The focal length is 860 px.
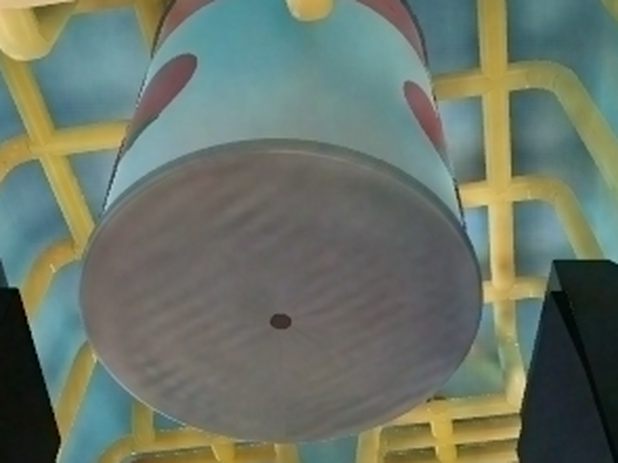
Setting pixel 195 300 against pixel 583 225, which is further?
pixel 583 225

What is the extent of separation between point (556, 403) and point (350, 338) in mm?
25

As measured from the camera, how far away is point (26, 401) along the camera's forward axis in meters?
0.085

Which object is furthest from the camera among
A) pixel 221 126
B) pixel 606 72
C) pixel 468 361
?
pixel 468 361

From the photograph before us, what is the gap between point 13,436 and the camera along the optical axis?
0.270 ft

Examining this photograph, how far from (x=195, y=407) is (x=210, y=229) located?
2.8cm

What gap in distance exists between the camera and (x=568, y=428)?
7.9cm

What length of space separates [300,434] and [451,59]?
0.244 feet

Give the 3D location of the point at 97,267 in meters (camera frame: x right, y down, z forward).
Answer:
(-0.023, 0.004, 0.092)

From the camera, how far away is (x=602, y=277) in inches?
3.31

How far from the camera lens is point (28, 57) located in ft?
0.285

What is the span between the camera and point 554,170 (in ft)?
0.541

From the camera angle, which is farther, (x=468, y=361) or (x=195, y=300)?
(x=468, y=361)

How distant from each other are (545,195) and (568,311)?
3.18 inches

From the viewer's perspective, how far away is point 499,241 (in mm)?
166

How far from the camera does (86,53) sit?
0.150 meters

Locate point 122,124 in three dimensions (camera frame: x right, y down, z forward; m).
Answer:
(-0.033, -0.019, 0.151)
